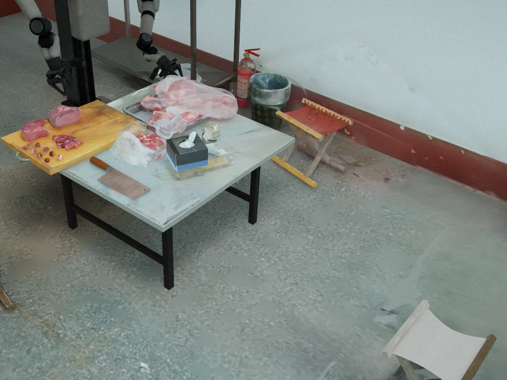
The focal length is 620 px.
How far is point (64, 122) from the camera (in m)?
2.556
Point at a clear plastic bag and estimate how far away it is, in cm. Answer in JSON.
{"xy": [180, 101], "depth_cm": 263.7}
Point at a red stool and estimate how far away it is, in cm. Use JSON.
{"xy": [302, 119], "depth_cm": 312.4}
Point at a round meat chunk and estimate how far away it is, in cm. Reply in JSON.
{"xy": [57, 117], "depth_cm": 253.3}
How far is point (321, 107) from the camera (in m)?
3.180
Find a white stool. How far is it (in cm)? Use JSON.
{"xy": [449, 348], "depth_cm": 196.5}
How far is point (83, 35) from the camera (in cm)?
277.8
